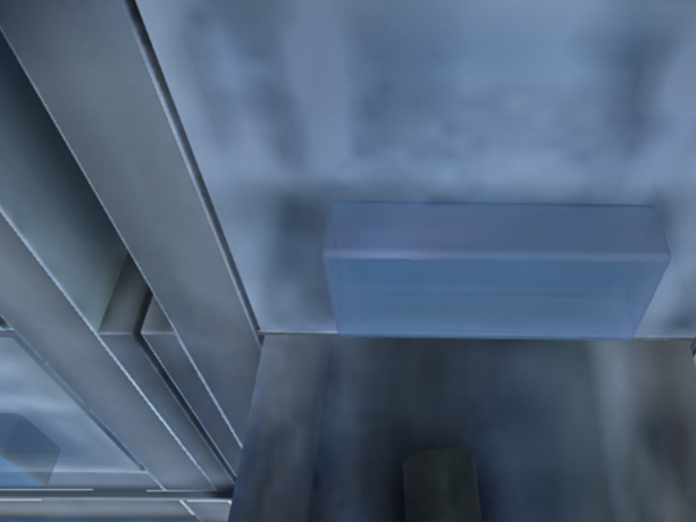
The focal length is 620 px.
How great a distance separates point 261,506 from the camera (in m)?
0.088

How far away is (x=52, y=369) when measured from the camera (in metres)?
0.101

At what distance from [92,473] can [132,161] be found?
0.305 ft

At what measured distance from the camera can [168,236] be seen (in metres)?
0.075

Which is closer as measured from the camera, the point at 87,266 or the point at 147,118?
the point at 147,118

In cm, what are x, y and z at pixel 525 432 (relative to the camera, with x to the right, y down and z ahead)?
(3.8, 3.7, 12.7)

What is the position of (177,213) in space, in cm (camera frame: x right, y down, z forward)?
(-1.8, -0.5, 7.2)

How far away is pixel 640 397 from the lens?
101mm

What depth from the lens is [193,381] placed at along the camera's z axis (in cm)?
10.2

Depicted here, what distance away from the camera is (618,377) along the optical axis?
0.114 meters

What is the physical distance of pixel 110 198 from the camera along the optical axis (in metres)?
0.071

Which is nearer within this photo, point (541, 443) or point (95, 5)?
point (95, 5)

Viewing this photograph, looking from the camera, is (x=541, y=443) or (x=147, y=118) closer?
(x=147, y=118)

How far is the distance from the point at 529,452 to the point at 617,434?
0.019 m

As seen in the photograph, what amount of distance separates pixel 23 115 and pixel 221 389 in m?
0.048

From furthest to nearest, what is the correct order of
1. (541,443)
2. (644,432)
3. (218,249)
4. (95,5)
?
(541,443)
(644,432)
(218,249)
(95,5)

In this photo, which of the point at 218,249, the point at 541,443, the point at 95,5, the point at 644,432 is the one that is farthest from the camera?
the point at 541,443

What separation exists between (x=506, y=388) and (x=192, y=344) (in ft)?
0.239

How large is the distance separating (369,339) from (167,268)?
74 millimetres

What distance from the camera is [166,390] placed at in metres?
0.104

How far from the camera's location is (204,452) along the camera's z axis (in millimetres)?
123

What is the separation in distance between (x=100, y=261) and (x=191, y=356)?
0.72 inches

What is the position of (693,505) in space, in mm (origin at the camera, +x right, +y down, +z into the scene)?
(47, 34, 78)
